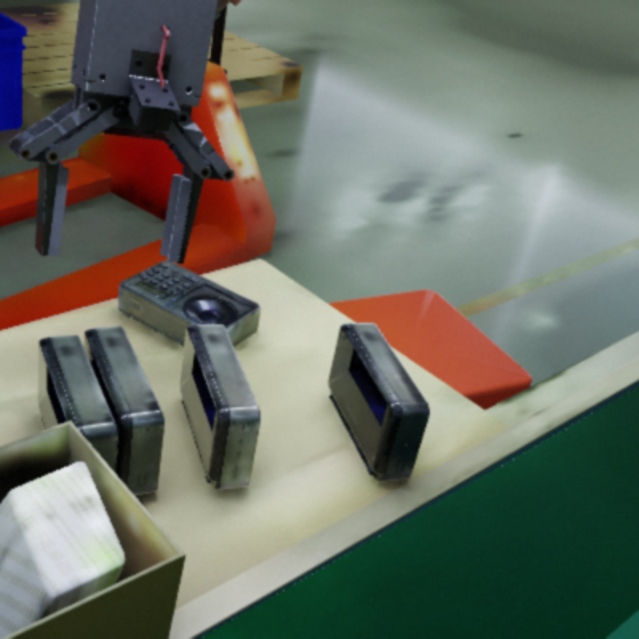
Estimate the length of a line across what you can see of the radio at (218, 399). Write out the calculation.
Actual size ≈ 12.4 cm
Endpoints: (195, 324), (245, 487)
Size in the image = sqrt((245 - 195)^2 + (487 - 324)^2) = 170 px
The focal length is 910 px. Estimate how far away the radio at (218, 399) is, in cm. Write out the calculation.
Distance = focal length * actual size / size in the image = 910 * 12.4 / 170 = 66.4 cm
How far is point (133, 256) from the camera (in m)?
2.321
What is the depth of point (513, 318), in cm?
245.5
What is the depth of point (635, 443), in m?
0.728
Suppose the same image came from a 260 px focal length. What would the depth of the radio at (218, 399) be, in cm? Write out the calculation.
Distance = focal length * actual size / size in the image = 260 * 12.4 / 170 = 19.0 cm
